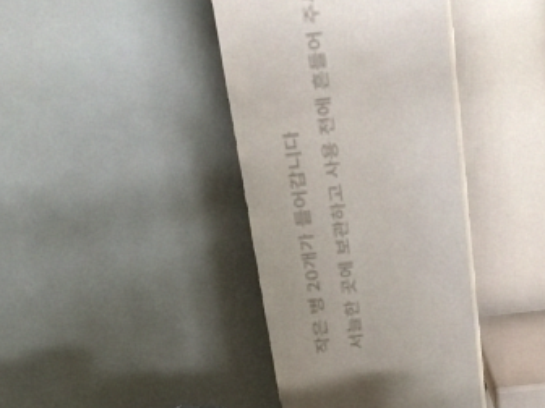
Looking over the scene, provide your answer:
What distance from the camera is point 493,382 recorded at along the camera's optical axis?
0.176 m

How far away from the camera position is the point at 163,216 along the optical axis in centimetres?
19.8

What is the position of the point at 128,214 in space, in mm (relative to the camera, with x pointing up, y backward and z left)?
(-2, -199, 27)

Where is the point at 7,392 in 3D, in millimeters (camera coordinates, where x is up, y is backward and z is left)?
(-38, -213, 53)

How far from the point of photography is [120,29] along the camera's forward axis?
18.7 cm

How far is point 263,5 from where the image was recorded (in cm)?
15.4

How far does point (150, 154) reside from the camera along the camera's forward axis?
0.194 meters

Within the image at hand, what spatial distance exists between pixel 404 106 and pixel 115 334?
82 mm

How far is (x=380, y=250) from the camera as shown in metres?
0.165

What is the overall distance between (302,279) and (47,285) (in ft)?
0.199

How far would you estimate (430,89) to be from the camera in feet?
0.513

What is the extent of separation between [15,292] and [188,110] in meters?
0.051

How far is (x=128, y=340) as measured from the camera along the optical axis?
0.207 meters

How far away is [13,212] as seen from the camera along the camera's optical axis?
7.88 inches

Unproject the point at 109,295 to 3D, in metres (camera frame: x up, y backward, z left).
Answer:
(-0.018, -0.204, 0.032)
